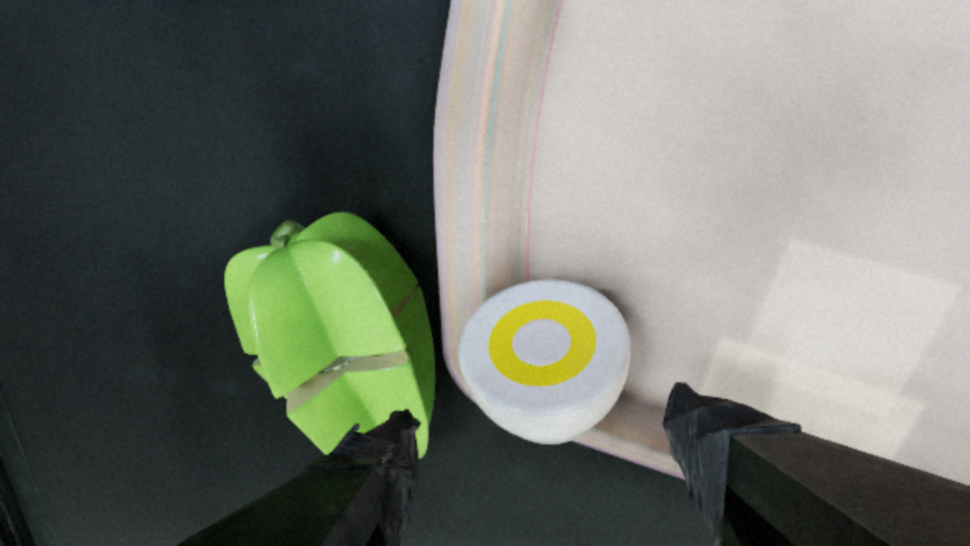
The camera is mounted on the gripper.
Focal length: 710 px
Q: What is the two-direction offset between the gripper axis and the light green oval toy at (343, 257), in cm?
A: Go 4.3 cm left and 2.3 cm up.
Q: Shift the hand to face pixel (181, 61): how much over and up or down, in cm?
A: Approximately 9.3 cm left and 5.7 cm up.
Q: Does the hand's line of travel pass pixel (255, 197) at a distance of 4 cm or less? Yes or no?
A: No
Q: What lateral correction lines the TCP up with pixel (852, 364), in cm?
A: Looks like 7.2 cm right.
